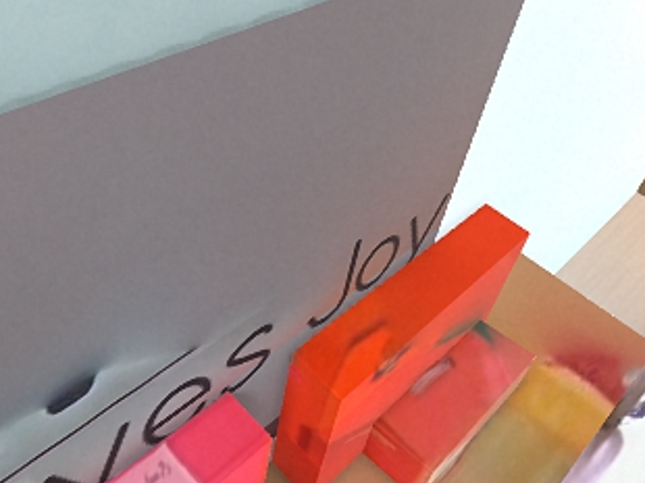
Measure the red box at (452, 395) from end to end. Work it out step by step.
Physical size ~ 35.8 cm
Edges: (385, 473), (505, 336)
Size in the image = sqrt((505 - 385)**2 + (473 - 336)**2) = 182 px
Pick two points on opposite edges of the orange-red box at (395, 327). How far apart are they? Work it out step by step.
Physical size ~ 60.6 cm
Edges: (272, 460), (502, 214)
Size in the image = sqrt((502 - 272)**2 + (460 - 214)**2) = 337 px
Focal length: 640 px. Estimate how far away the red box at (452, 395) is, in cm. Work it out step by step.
Depth = focal length * physical size / size in the image = 640 * 35.8 / 182 = 125.9 cm
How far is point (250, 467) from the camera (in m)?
0.81
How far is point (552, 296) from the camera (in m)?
1.55
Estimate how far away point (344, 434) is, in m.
1.01
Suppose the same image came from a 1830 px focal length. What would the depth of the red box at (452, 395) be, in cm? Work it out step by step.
Depth = focal length * physical size / size in the image = 1830 * 35.8 / 182 = 360.0 cm
